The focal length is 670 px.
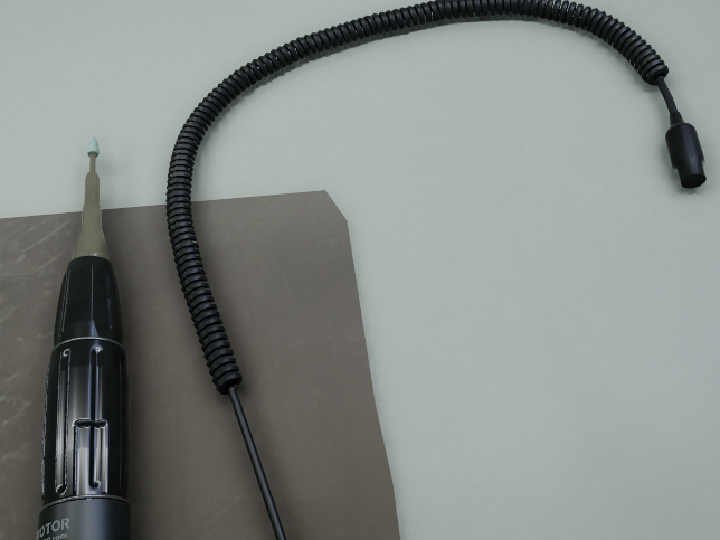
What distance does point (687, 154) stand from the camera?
0.257 metres

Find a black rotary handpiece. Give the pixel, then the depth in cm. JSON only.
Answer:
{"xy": [87, 396], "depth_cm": 20.5}

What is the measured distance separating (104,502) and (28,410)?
0.064 meters

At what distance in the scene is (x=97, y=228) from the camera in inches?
10.08

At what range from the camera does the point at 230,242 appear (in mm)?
265

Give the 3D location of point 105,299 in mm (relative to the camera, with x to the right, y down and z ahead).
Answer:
(-91, 10, 233)

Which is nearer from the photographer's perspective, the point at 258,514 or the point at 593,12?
the point at 258,514

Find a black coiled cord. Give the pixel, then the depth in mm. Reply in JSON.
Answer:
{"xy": [223, 95], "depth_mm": 303}

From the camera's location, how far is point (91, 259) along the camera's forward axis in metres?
0.241

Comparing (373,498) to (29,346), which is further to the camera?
(29,346)

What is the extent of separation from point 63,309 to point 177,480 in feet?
0.238

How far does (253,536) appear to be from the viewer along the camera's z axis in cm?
20.3

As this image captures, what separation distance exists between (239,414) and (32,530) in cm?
7.6

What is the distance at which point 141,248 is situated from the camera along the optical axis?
26.7 centimetres

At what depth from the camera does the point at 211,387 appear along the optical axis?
0.231 metres

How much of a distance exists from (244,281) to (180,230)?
32 millimetres

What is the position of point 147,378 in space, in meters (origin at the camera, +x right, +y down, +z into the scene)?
(-0.077, 0.039, 0.235)

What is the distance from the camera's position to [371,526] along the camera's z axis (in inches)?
7.96

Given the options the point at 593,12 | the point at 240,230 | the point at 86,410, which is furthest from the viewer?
the point at 593,12
